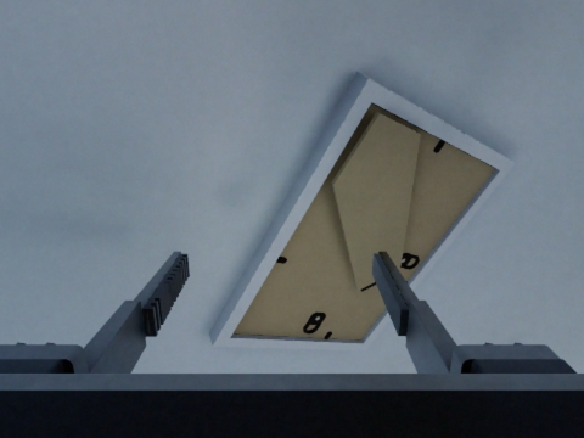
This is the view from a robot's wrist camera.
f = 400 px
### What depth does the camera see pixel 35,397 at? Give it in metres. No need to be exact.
0.09 m

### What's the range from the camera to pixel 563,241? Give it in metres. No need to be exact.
0.41 m

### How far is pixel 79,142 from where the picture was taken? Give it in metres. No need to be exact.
0.18 m

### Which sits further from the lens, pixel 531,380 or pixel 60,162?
pixel 60,162

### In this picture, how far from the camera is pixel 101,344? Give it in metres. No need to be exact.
0.12 m

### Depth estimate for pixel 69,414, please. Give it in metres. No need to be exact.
0.08 m

